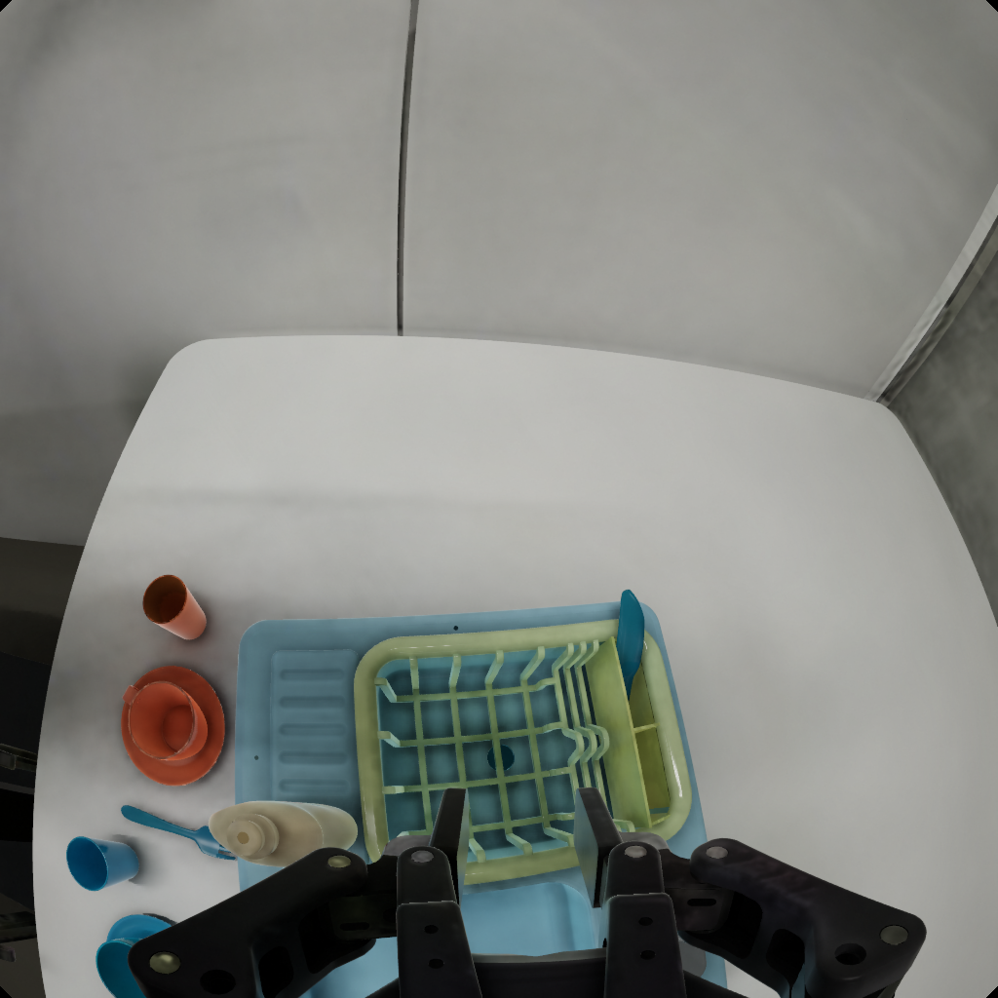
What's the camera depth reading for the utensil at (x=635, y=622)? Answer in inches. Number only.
11
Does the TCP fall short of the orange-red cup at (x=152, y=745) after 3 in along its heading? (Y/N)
Y
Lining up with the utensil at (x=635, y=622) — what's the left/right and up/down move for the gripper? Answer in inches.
3 to the right / 2 up
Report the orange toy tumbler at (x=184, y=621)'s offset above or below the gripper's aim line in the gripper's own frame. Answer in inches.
1 up
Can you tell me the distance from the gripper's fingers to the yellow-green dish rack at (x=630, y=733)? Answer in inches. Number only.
6
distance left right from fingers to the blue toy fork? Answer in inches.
9 to the left
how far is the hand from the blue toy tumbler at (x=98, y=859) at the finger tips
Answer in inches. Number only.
14
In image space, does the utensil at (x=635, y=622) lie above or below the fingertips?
above
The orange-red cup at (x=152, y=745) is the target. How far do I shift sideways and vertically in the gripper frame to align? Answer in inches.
10 to the left / 3 down
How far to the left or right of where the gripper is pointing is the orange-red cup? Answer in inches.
10 to the left
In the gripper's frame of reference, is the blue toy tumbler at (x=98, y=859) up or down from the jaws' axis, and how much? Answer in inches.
6 down
